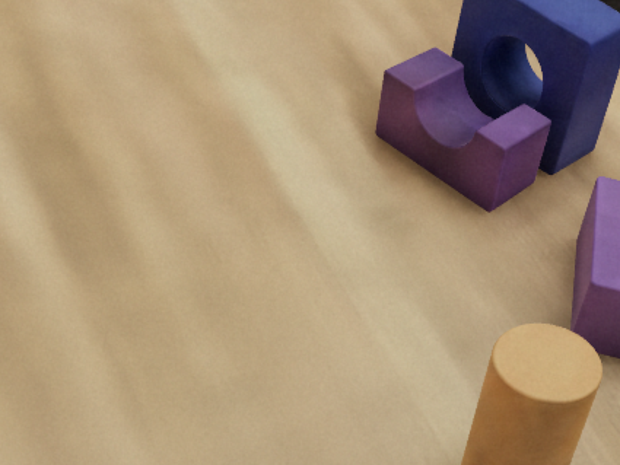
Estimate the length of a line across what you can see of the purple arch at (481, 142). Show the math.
Physical span ≈ 8.6 cm
Edges: (383, 79), (535, 176)
Span in pixels = √((535 − 383)² + (176 − 79)²) = 180 px
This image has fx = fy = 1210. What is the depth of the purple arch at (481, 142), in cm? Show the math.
Depth = focal length × physical span / span in pixels = 1210 × 8.6 / 180 = 57.8 cm
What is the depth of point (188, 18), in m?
0.644
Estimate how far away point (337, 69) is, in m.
0.640
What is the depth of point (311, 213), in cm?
55.5
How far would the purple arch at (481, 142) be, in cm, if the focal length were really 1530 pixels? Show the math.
Depth = focal length × physical span / span in pixels = 1530 × 8.6 / 180 = 73.1 cm
